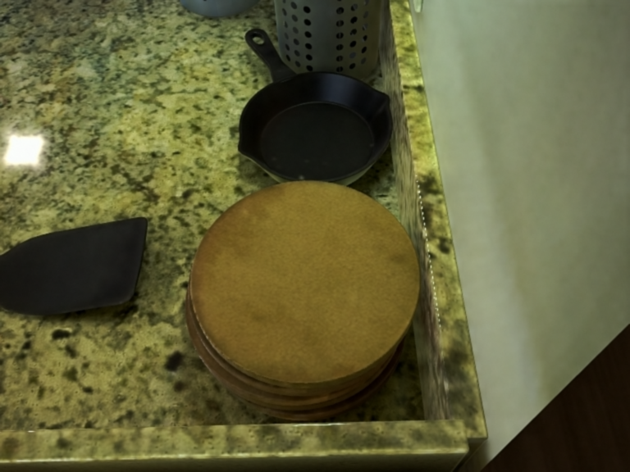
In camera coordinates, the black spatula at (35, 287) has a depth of 53.2 centimetres.
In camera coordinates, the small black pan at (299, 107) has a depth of 64.8 centimetres.
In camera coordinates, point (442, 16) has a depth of 44.3 centimetres.
